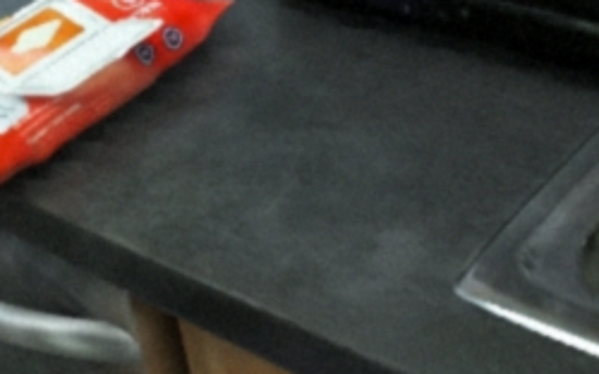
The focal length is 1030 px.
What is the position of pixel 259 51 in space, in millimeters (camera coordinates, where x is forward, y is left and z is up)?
(811, 31, 107)

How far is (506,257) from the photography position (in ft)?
1.816

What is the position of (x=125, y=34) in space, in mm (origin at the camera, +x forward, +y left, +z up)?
(730, 125, 110)

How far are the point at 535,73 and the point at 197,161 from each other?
242 millimetres

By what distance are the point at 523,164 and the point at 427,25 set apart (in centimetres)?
17.1

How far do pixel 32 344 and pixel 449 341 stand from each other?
0.314m

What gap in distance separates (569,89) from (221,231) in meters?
0.258

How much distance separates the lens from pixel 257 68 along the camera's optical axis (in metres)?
0.787

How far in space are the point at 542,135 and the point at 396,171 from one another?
95 millimetres

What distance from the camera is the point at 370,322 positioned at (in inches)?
20.85

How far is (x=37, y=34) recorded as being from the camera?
29.61 inches

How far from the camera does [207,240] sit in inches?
23.83

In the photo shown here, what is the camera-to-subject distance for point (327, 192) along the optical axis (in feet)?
2.073

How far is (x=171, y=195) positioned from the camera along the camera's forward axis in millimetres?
651

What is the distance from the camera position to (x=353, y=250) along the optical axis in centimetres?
58.1

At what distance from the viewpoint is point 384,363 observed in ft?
1.654

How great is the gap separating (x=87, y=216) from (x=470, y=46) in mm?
315

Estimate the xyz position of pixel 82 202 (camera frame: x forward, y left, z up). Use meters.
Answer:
(0.657, 0.140, -0.010)
